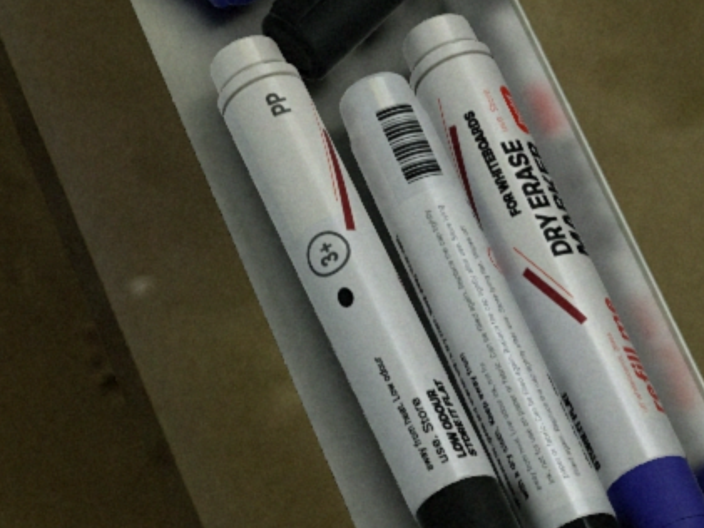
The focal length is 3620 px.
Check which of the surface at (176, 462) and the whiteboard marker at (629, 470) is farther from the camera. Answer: The surface at (176, 462), it's more distant.
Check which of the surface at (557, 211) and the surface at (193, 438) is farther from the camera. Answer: The surface at (193, 438), it's more distant.
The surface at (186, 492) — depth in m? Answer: Its depth is about 1.53 meters.
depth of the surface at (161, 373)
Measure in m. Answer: Close to 1.56 meters.
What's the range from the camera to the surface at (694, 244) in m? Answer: Close to 1.56 meters.
